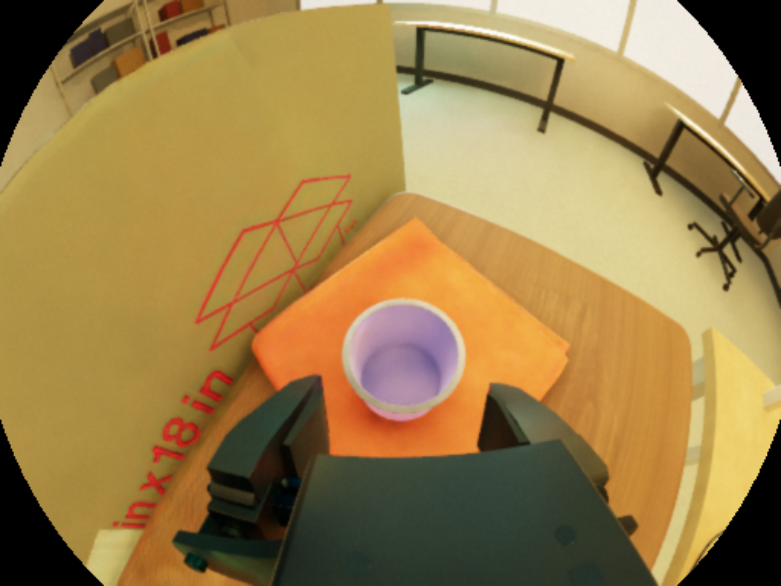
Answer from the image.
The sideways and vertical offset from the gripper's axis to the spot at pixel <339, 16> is 0.04 meters left and 0.20 meters up.
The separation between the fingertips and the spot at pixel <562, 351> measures 0.12 meters.
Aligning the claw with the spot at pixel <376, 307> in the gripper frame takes 0.01 meters left and 0.03 meters up.
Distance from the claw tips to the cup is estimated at 0.06 meters.
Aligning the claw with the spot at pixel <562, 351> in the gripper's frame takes 0.10 meters right and 0.01 meters down.
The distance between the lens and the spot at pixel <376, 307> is 0.12 meters.
